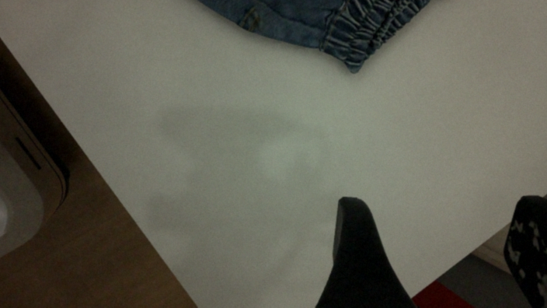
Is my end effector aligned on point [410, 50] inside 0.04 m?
No
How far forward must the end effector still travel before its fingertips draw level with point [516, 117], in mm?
290 mm
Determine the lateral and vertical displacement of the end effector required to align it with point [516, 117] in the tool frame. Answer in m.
Right by 0.194 m, then down by 0.077 m
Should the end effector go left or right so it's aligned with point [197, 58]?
Left
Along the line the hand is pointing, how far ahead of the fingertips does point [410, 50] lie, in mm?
278 mm
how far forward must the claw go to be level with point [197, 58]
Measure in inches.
9.0 in
